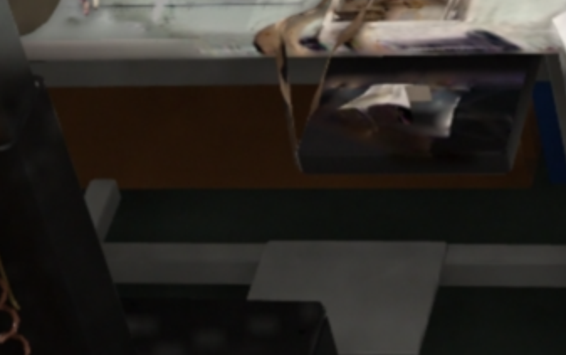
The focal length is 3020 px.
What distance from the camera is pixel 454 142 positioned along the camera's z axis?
144.61 inches

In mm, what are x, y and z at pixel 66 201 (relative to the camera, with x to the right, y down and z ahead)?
(-272, 29, 3790)

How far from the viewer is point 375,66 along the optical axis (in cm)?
381.8

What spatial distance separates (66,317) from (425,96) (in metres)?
0.535

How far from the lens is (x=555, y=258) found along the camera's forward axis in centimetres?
434.9

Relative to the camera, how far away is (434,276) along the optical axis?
435.3 cm

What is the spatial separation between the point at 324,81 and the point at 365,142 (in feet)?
0.463

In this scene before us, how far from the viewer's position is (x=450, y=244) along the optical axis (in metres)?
4.419

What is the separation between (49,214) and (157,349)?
44.0 cm

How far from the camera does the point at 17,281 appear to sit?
379.1cm

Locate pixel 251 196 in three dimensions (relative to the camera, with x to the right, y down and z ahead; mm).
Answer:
(-50, 29, 4742)

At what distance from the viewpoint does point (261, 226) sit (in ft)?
15.360

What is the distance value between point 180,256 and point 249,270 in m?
0.109

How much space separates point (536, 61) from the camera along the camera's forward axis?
3784mm

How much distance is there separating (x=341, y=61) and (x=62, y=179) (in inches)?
15.19

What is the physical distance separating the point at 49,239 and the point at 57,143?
0.121 m

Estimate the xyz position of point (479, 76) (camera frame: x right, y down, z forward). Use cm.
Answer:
(24.5, -12.6, 375.8)

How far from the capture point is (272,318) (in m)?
4.116
